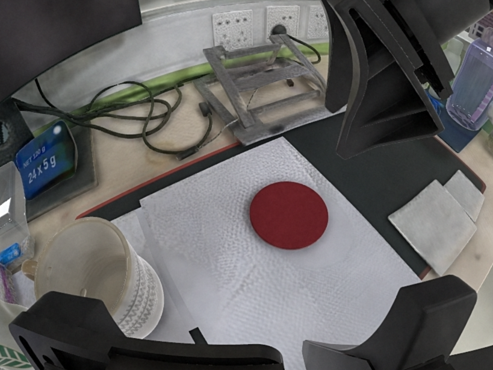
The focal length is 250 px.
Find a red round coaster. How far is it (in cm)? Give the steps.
Position in the image: (276, 203)
Endpoints: (249, 215), (328, 215)
Apparent size = 328 - 249 = 79 px
True size: about 8.5 cm
Depth = focal length * true size / apparent size = 250 * 8.5 / 79 = 26.9 cm
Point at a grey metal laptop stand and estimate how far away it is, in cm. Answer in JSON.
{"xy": [272, 70], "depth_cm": 40.5}
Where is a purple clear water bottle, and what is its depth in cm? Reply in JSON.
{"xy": [479, 81], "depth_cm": 31.3}
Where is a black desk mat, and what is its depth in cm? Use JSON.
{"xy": [405, 166], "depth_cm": 32.3}
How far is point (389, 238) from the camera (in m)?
0.25
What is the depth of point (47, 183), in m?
0.28
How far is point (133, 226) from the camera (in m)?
0.26
